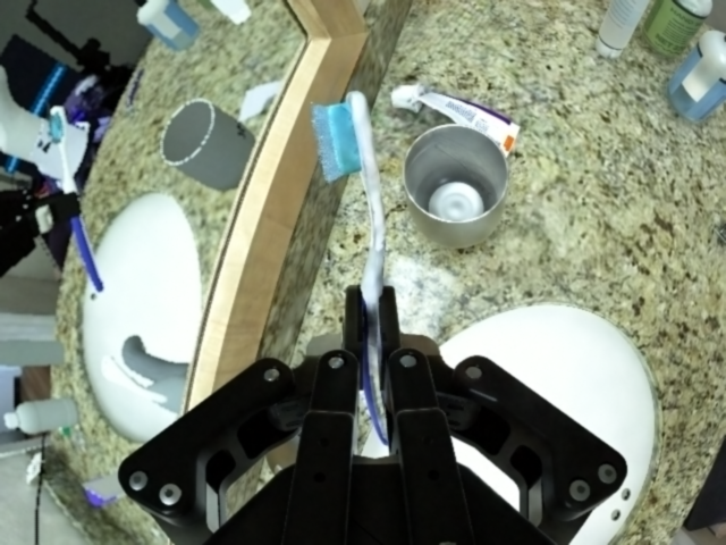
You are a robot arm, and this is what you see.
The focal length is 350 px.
Looking at this photo, what's the depth of the green soap bottle near (673, 30)? No need to be exact. Don't use digits.
Twenty-three centimetres

Would you say the point at (53, 335) or the toothbrush near (352, 144) is farther from the camera?
The point at (53, 335)

Is the grey metal cup near (449, 167) out past 40 centimetres from the camera? Yes or no?
No

Compute the depth of the blue soap bottle near (686, 95) in camera coordinates. No need to be exact. Don't use digits.
Twenty-four centimetres

In three-dimensional space, how far apart are the toothbrush near (352, 144) and the blue soap bottle near (686, 95)? No need to be exact. Don't use digits.
Forty-four centimetres

How far is the green soap bottle near (673, 30) to the grey metal cup near (449, 167)? No need to be exact. Don't use digits.
Thirty-seven centimetres

